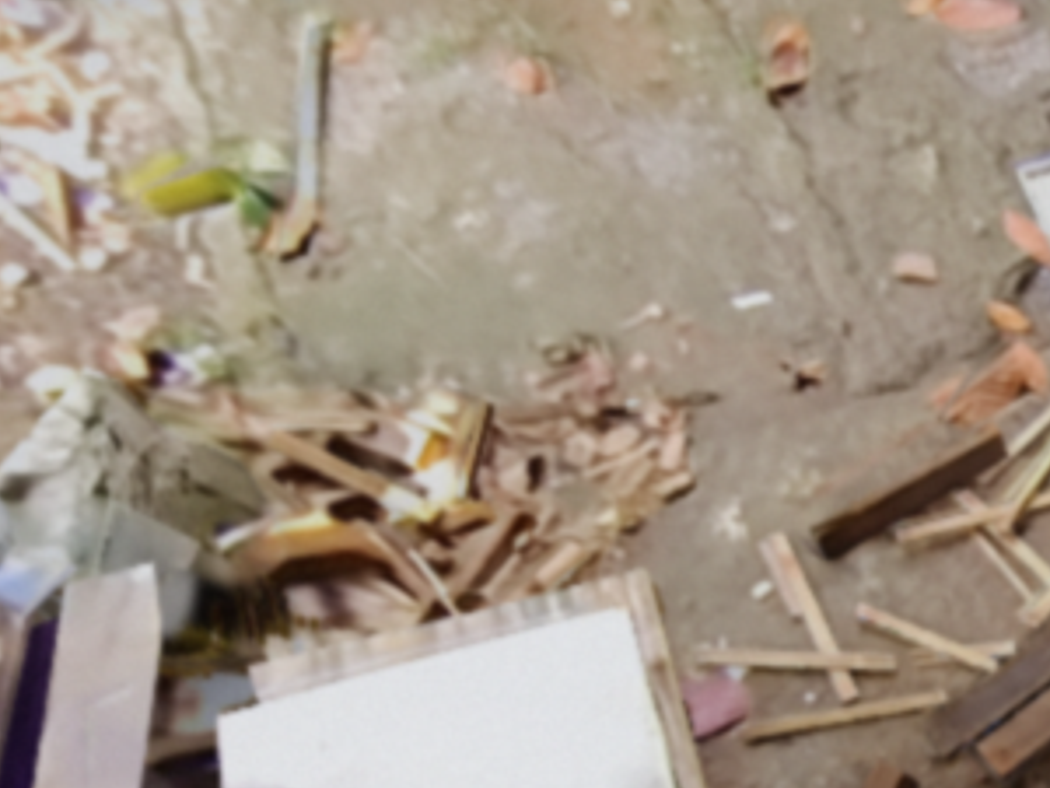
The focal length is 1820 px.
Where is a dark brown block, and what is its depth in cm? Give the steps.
Location: (908, 495)
Edge pixels: (818, 545), (1003, 437)
Size in pixels = sqrt((1003 - 818)**2 + (545 - 437)**2) = 214 px
Physical size ~ 30.9 cm
Depth = focal length * physical size / size in pixels = 1820 * 30.9 / 214 = 262.8 cm
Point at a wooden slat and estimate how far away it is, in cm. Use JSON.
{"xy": [1034, 618], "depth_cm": 248.8}
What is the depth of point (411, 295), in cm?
309.9
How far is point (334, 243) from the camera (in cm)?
321.1
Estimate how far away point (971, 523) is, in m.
2.59
